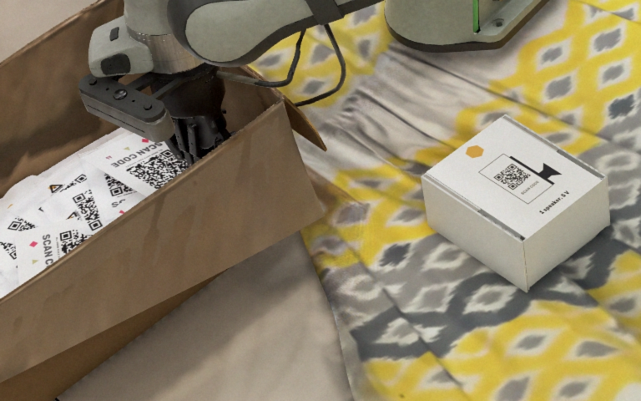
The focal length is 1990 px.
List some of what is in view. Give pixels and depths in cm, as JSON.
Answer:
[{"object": "white product box", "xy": [521, 189], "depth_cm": 202.6}]

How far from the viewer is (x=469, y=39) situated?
2267mm

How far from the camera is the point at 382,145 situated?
220.9 cm

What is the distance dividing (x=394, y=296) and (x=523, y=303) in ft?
0.439

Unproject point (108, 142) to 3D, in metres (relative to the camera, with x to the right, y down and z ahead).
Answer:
(-0.237, -0.065, 2.228)

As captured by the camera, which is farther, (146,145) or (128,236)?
(146,145)

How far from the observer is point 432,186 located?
80.78 inches

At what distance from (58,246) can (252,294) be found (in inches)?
8.40

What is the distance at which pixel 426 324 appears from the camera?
201.1 cm

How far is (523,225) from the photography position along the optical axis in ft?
6.523

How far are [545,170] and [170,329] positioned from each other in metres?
0.421

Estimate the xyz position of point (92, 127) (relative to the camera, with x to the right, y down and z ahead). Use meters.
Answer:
(-0.258, -0.082, 2.244)

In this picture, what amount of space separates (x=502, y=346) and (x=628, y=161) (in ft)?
0.942

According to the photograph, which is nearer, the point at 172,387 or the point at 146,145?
the point at 172,387

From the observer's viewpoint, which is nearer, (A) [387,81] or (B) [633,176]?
(B) [633,176]

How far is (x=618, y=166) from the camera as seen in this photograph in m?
2.132

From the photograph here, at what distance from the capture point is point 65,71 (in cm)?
219.0

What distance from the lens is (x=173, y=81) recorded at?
198.2 centimetres
